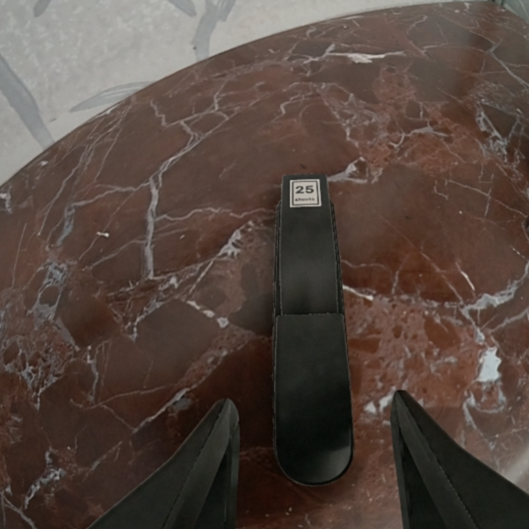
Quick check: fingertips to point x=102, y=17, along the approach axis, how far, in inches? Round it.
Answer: 9 inches.
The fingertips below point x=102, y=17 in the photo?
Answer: Yep.
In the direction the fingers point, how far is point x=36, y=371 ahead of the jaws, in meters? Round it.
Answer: 0.04 meters.
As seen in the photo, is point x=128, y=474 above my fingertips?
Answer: Nope.
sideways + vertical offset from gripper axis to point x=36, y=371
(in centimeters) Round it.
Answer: 18 centimeters left, 4 centimeters down.
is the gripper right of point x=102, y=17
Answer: Yep.
